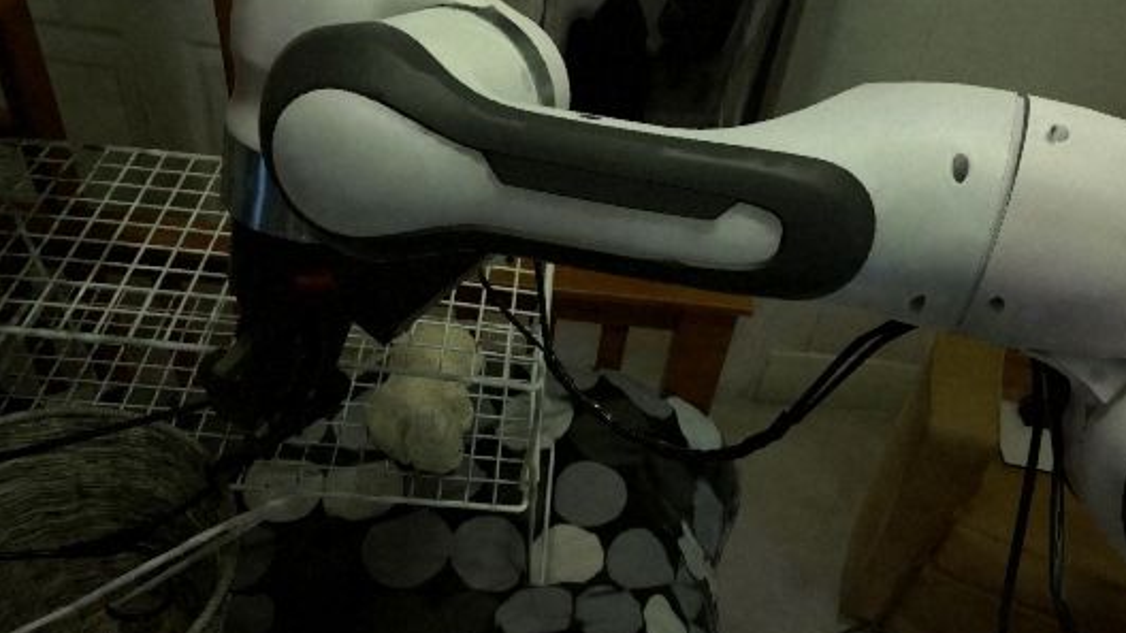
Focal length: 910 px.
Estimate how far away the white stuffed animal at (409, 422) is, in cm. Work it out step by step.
Physical size ≈ 9.9 cm
Endpoints: (367, 417), (467, 430)
Size in the image = sqrt((467 - 367)^2 + (430 - 417)^2) = 101 px
Distance from the camera = focal length * physical size / size in the image = 910 * 9.9 / 101 = 89.2 cm
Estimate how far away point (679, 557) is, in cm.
110.1
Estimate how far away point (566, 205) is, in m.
0.363
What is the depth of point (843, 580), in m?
1.942
